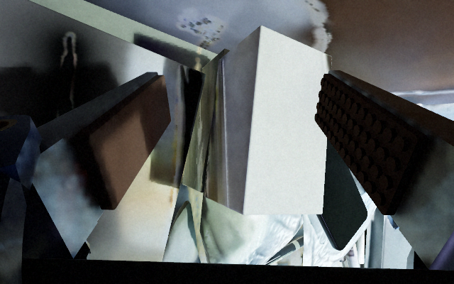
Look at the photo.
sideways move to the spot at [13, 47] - left: 0.149 m
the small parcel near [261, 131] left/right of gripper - right
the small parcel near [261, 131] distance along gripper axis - 0.032 m
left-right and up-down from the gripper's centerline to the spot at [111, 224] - left: 0.094 m, then down: 0.107 m
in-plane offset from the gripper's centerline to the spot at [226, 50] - left: 0.012 m, then up: 0.002 m
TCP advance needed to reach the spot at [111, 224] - 0.020 m
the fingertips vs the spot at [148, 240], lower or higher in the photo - higher
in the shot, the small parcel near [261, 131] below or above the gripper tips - below
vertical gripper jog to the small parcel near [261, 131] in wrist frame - down: 0.034 m
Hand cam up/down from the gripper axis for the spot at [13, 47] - up
